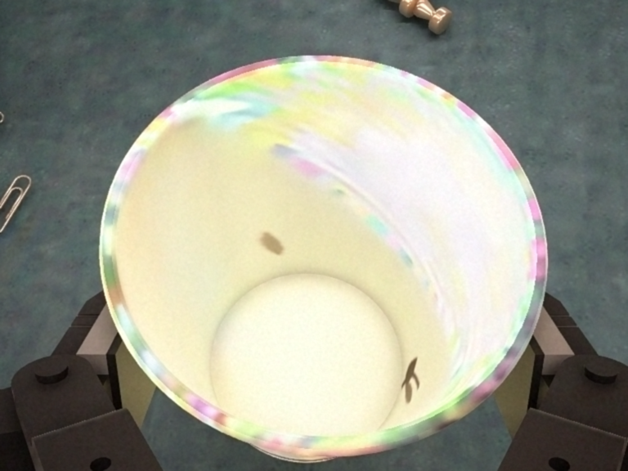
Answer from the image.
Q: Distance of the beaded rod at (438, 17) from the lens? A rough figure will do.
A: 12 inches, roughly.
Q: The silver paperclip at (22, 195) — depth? A rough figure will do.
A: The camera is 11 inches from the silver paperclip at (22, 195).
Q: Say the depth of the spot at (105, 217). A rough figure will do.
A: It's 5 inches away.
